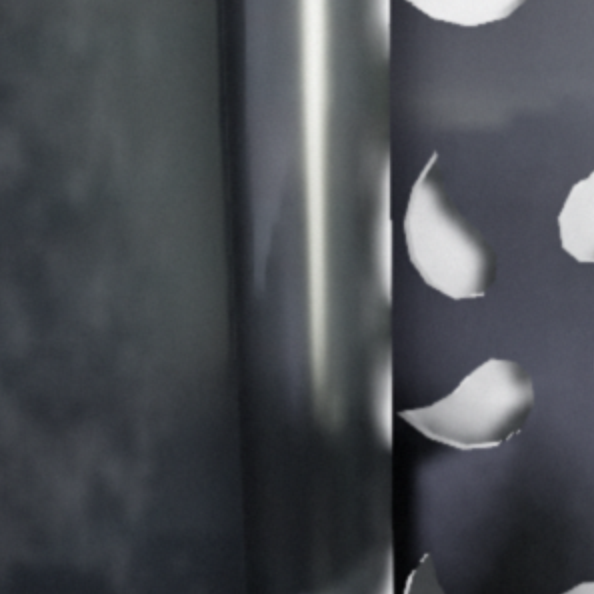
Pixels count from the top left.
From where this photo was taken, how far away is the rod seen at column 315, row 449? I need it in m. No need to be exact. The rod seen at column 315, row 449 sits about 0.09 m away.
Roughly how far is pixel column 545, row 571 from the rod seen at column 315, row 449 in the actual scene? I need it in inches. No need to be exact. It comes to 1 in.
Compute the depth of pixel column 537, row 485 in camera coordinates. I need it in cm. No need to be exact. It's about 9 cm away.
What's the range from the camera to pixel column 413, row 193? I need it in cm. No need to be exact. About 10 cm from the camera.
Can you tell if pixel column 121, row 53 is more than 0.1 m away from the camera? No
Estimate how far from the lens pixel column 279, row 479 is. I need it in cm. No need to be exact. 9 cm, roughly.
